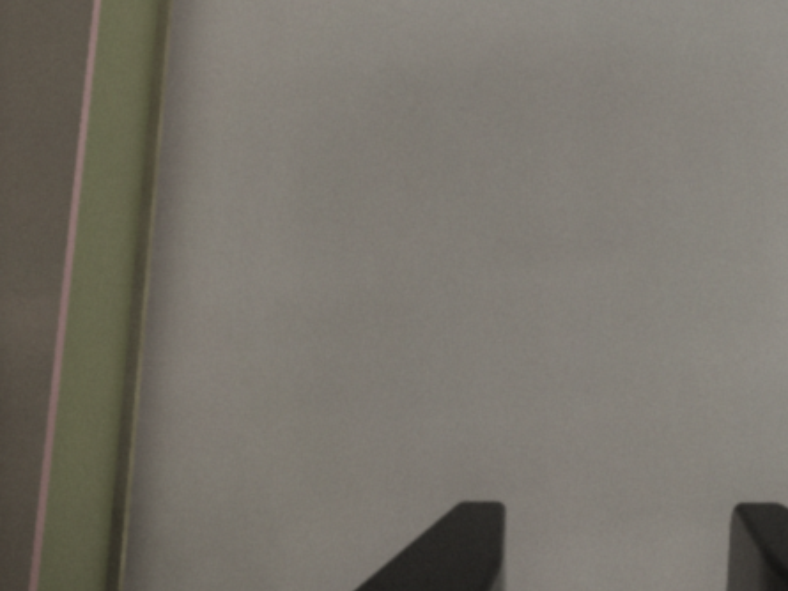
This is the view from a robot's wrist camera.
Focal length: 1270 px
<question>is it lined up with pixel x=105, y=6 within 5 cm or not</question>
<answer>no</answer>
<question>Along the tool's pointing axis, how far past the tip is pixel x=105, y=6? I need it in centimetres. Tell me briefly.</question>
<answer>5.1 cm along the approach axis.</answer>
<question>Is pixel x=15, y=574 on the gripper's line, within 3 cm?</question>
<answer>no</answer>
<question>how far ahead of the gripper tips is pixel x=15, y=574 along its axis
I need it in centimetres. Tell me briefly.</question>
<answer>0.6 cm or so.</answer>
